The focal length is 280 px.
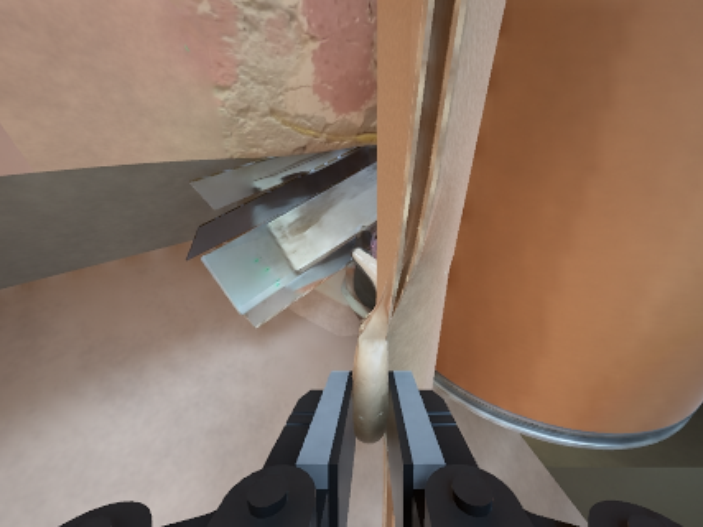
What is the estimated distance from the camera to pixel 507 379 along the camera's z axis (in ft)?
0.824

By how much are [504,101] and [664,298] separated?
0.171 m

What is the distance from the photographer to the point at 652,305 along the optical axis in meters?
0.176

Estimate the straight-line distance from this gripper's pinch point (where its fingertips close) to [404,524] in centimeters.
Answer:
3.0

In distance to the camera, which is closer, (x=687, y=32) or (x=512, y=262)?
(x=687, y=32)

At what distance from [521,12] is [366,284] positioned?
131.7cm

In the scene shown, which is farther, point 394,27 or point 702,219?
point 394,27

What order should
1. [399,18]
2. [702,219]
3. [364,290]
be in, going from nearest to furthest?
1. [702,219]
2. [399,18]
3. [364,290]

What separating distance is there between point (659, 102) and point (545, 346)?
6.90 inches

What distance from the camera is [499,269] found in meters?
0.217

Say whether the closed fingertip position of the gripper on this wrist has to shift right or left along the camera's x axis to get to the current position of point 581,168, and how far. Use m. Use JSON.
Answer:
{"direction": "right", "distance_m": 0.137}

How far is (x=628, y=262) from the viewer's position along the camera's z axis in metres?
0.169

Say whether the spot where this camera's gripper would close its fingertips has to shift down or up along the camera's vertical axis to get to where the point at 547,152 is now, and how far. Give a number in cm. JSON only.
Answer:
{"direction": "up", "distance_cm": 11.1}

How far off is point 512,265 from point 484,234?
0.032 metres

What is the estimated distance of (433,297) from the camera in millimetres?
114

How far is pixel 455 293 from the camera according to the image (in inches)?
10.14

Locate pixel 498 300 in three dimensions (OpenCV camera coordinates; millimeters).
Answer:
(126, 32, 227)

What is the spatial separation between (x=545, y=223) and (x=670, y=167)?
0.065 meters

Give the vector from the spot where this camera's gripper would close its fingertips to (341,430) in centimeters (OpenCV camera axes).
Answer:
(-0.7, -1.0, -2.2)

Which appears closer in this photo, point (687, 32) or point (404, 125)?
point (687, 32)

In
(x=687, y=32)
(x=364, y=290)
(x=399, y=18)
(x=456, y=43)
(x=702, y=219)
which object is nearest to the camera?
(x=456, y=43)

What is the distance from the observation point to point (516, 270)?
208 millimetres

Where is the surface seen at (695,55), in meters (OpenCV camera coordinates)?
(0.167, -0.101, 0.122)

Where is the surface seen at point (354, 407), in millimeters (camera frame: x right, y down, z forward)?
(1, 36, 69)

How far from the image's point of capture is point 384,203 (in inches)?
12.90

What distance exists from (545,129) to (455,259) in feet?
0.383

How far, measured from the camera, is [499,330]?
0.237 metres
